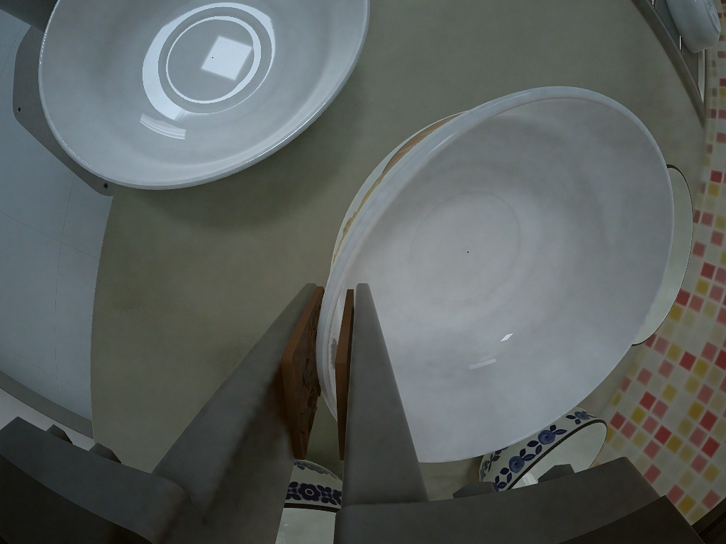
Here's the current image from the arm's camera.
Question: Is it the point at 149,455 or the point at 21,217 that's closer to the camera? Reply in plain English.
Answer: It's the point at 149,455.

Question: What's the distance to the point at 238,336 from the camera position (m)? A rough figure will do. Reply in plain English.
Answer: Its depth is about 0.19 m.

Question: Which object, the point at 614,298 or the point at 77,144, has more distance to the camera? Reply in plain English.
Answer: It would be the point at 614,298.

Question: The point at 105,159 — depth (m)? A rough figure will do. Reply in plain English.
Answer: About 0.10 m from the camera.

